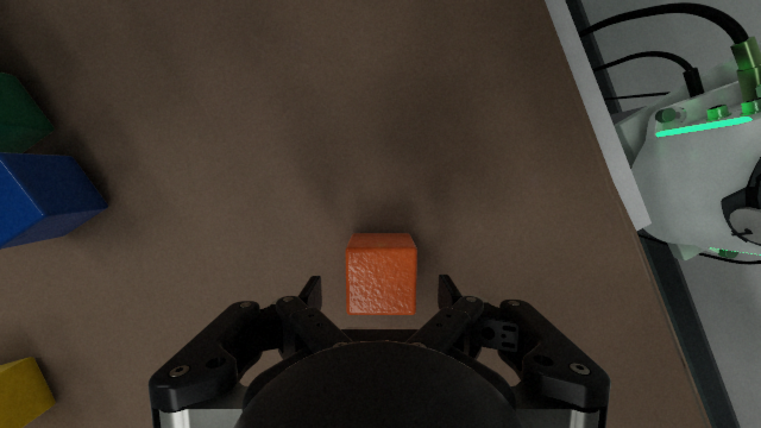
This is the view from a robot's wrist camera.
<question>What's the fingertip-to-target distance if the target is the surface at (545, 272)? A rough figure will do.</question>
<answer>Around 6 inches, I'd say.</answer>
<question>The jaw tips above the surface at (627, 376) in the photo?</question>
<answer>Yes.</answer>
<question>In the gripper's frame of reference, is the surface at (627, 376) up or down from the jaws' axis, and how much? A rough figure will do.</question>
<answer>Estimate: 4 inches down.</answer>
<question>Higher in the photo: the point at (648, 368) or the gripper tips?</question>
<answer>The gripper tips are higher in the photo.</answer>
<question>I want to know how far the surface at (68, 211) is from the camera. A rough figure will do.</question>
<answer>About 8 inches.</answer>
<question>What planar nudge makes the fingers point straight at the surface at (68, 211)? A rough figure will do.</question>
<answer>The offset is 9 inches to the left and 2 inches up.</answer>
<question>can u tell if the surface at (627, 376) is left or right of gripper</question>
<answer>Right.</answer>
